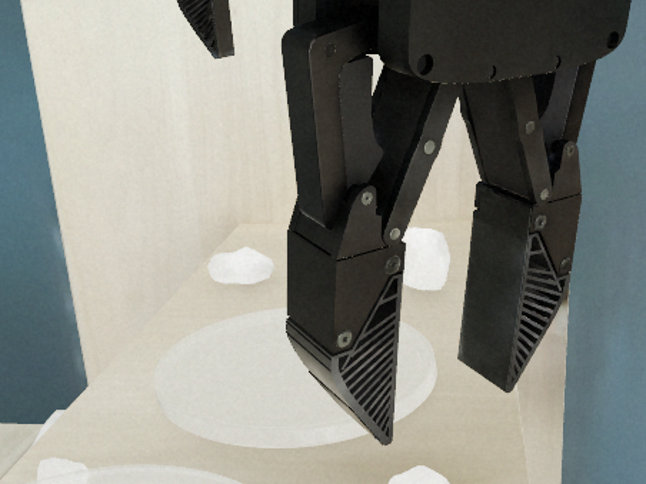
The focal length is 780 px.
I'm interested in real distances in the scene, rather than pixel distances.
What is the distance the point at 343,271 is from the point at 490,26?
0.245 feet

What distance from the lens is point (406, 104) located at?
22.0 centimetres

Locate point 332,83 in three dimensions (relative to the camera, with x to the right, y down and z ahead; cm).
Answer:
(0.2, -4.0, 19.8)

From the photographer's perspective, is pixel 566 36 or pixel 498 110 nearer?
pixel 566 36

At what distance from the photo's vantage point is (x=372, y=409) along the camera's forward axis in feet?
0.805

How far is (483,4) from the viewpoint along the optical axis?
19.1cm

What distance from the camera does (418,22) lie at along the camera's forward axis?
0.182m

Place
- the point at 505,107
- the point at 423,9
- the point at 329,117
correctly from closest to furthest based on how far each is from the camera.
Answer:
1. the point at 423,9
2. the point at 329,117
3. the point at 505,107

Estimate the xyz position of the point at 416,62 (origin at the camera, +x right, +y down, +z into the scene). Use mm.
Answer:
(22, -43, 186)

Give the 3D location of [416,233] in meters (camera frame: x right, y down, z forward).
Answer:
(0.068, -0.006, 0.564)

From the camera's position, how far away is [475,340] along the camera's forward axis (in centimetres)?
28.8

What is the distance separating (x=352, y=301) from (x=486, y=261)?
0.073 metres

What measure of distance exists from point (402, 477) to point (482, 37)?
0.180 meters

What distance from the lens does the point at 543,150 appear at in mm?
242

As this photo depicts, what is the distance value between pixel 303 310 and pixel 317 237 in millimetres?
26

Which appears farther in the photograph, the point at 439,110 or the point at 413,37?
the point at 439,110

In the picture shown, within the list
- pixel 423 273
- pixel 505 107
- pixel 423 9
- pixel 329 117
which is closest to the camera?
pixel 423 9

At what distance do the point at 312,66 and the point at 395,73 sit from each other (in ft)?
0.132

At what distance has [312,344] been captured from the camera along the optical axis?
23.3 cm

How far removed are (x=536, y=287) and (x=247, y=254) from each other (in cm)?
35.3

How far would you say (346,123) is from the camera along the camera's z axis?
0.675 ft

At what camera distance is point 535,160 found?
242mm
